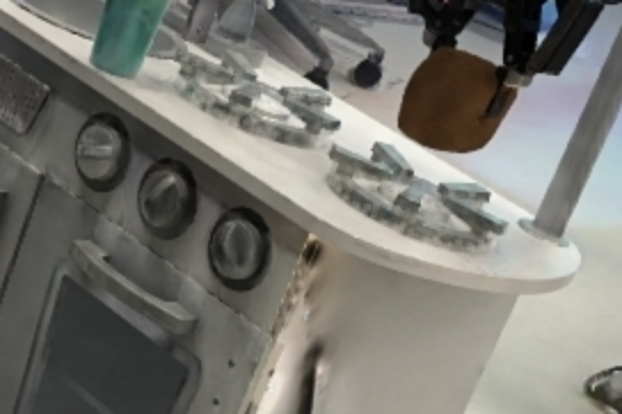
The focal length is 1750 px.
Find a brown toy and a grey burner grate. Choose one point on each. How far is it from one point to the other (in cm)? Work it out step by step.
Brown toy: at (458, 97), depth ≈ 119.4 cm
Grey burner grate: at (204, 81), depth ≈ 138.3 cm
Offset in the image plane ≈ 18.6 cm
Depth offset = 138.3 - 119.4 = 18.9 cm
Distance = sqrt(offset in the image plane^2 + depth offset^2) = sqrt(18.6^2 + 18.9^2) = 26.5 cm
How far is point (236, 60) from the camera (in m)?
1.387
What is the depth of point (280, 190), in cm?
119.1
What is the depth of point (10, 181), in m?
1.360
